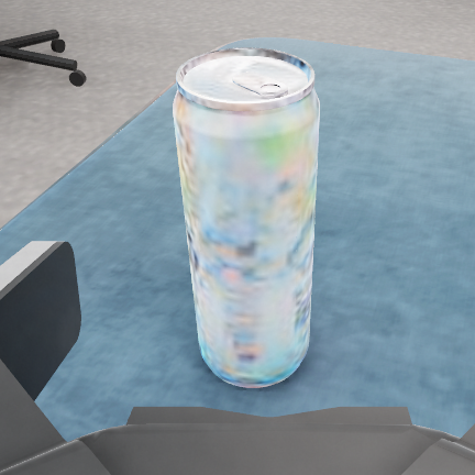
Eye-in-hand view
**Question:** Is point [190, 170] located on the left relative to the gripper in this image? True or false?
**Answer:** true

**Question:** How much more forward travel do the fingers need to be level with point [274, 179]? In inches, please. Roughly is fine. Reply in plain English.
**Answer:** Moving straight along its axis, the tool tip reaches the level of point [274, 179] after 4 inches.

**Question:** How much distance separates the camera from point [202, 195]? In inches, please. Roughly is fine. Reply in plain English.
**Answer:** In this image, the depth of point [202, 195] is roughly 9 inches.

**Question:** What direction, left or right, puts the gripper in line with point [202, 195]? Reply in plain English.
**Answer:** With respect to the fingers, point [202, 195] is located on the left.

